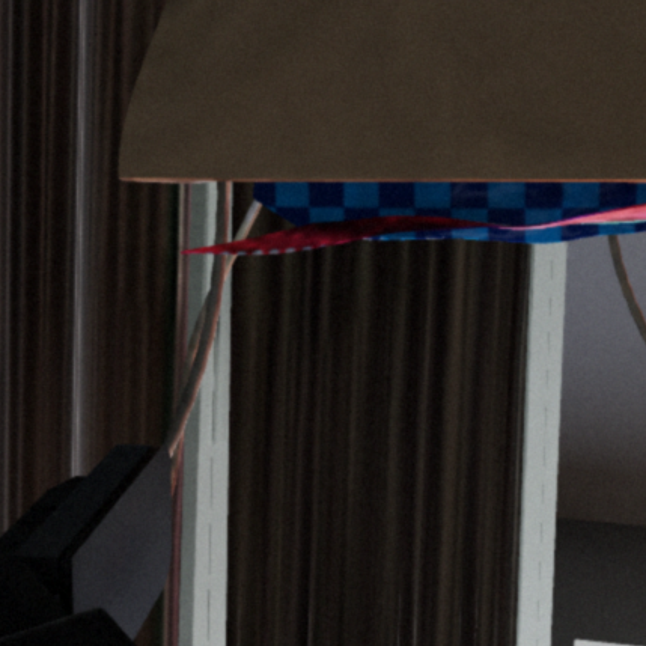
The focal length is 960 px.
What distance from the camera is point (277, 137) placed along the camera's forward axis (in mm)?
166

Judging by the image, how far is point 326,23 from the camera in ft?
0.524

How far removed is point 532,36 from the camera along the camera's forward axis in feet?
0.508

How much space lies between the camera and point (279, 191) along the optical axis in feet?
0.627

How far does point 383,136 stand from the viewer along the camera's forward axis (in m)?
0.163

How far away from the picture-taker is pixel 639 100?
0.153 meters

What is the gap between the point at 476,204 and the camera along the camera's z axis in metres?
0.178

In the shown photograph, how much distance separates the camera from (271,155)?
6.55 inches

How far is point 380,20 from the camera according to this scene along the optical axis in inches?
6.23
